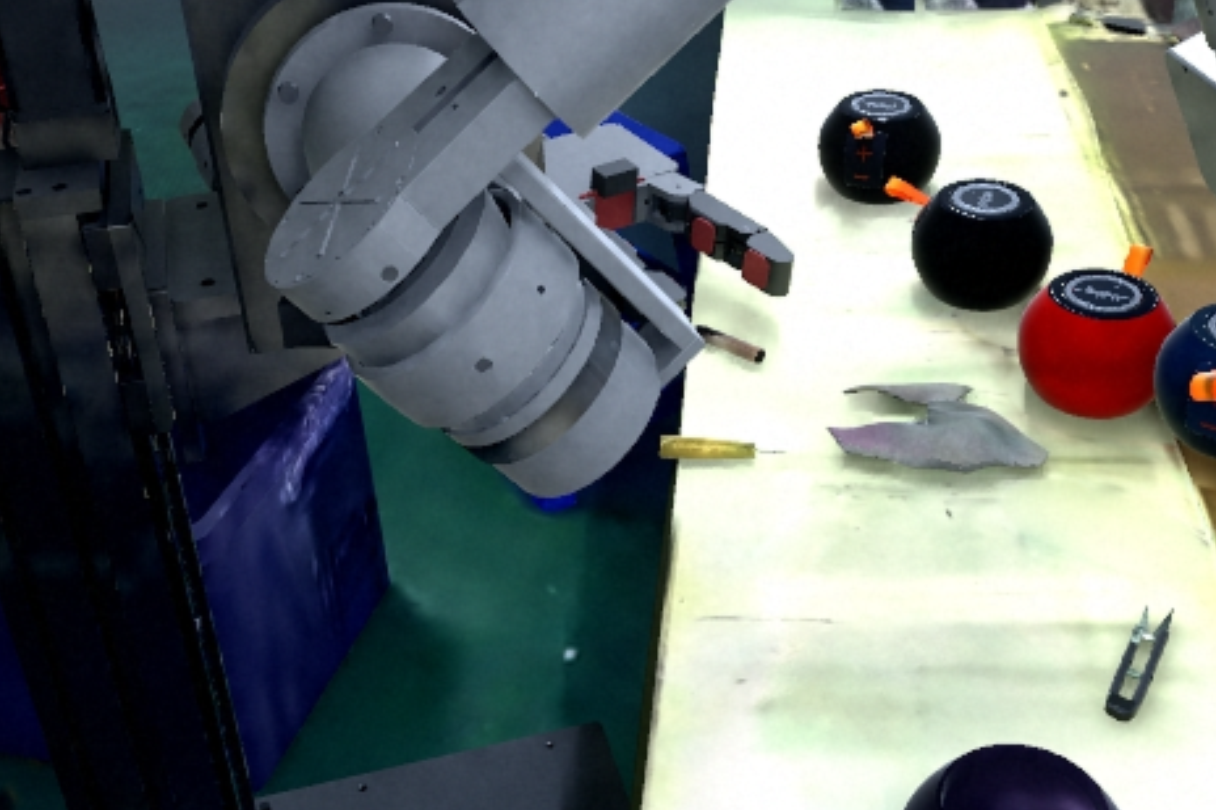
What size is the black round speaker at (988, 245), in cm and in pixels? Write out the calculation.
Physical size: about 12.9 cm
Opposite edges: (912, 245), (1052, 245)
Size in pixels = 1052 - 912 = 140 px
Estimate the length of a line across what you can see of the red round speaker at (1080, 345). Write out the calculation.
Physical size: about 12.8 cm
Opposite edges: (1020, 365), (1170, 316)
Size in pixels = sqrt((1170 - 1020)^2 + (365 - 316)^2) = 158 px
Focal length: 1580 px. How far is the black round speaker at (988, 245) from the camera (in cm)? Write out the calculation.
Depth = focal length * physical size / size in pixels = 1580 * 12.9 / 140 = 145.6 cm
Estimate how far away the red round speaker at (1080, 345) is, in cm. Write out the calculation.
Depth = focal length * physical size / size in pixels = 1580 * 12.8 / 158 = 128.0 cm
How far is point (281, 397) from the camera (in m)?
2.419
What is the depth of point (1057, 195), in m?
1.711
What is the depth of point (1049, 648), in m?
1.094
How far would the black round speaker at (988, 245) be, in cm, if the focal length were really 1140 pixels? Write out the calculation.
Depth = focal length * physical size / size in pixels = 1140 * 12.9 / 140 = 105.0 cm
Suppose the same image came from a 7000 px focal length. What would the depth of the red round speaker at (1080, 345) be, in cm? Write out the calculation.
Depth = focal length * physical size / size in pixels = 7000 * 12.8 / 158 = 567.1 cm
